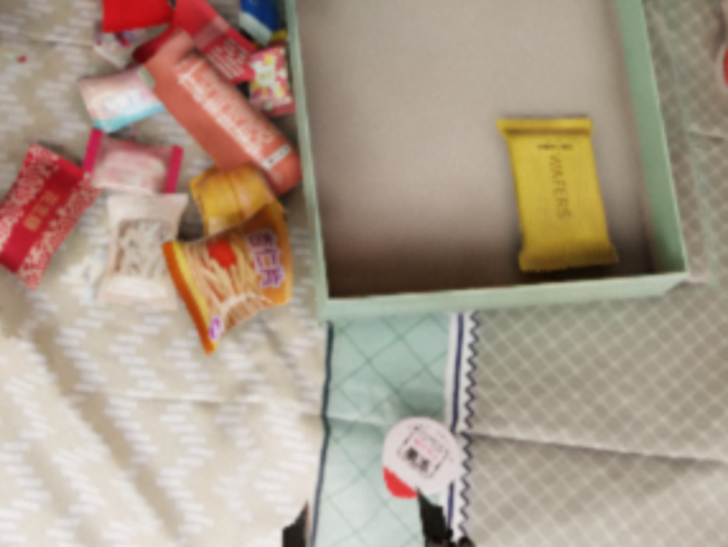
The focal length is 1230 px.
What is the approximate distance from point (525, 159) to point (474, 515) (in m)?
0.227

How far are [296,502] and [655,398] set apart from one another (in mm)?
235

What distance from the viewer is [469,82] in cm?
80.6

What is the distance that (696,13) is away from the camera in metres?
0.836

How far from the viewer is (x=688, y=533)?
744 mm

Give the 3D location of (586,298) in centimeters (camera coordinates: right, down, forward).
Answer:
(14.1, 1.6, 77.0)

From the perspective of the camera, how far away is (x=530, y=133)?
0.789 m

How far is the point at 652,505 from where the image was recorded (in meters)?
0.743

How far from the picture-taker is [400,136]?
791 millimetres

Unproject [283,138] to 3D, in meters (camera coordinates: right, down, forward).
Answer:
(-0.050, -0.085, 0.776)

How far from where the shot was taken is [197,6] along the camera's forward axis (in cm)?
78.5

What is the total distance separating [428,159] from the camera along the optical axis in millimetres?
789

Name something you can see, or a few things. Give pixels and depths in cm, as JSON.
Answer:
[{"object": "yellow wavy biscuit packet", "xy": [558, 197], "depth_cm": 77.8}, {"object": "long salmon pink packet", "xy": [263, 143], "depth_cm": 76.8}, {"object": "pale green open box", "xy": [378, 174], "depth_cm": 78.2}]
